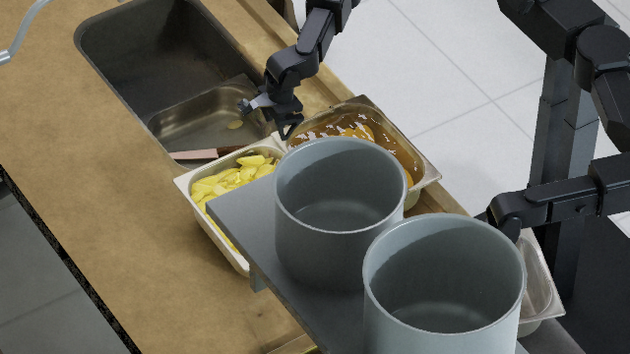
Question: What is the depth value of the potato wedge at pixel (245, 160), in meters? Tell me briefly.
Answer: 4.52 meters from the camera.

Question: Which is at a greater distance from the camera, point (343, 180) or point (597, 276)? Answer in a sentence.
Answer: Point (597, 276) sits farther back.

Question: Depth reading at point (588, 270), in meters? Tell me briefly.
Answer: Roughly 5.29 meters.

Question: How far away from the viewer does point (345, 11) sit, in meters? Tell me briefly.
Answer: Around 4.47 meters.

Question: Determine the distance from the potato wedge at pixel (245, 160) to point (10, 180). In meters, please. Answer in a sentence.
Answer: My estimate is 0.56 meters.

